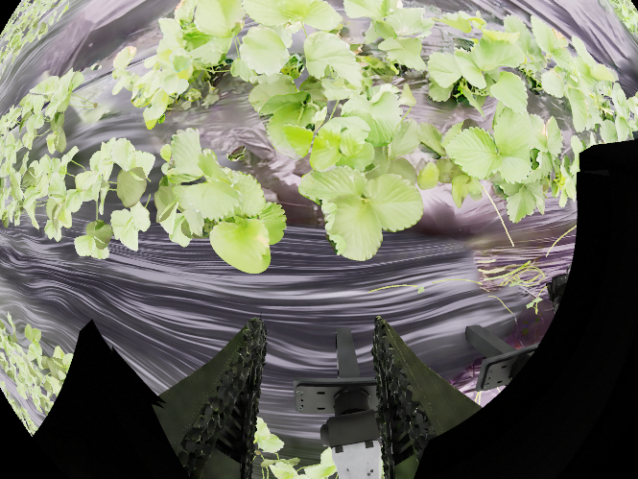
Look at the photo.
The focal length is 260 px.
Operator: What's the depth to pixel (376, 431)? Roughly is fine.
Robot: 24 cm.
Operator: Estimate how much forward motion is left before the fingertips come level with pixel (392, 51). Roughly is fine.
Robot: 32 cm.
Operator: Sideways and up-down adjustment to point the claw at pixel (376, 431)? Roughly is fine.
Robot: Right 7 cm, down 27 cm.
Operator: Shift needed to aim at pixel (392, 51), excluding any forward motion? Roughly is fine.
Robot: Right 10 cm, up 17 cm.
Operator: Which way should I jog the tool to line it up with pixel (465, 92), left or right?
Robot: Right.
Operator: How far ahead, along the approach direction, is pixel (465, 92) from the gripper fingers? Roughly is fine.
Robot: 29 cm.
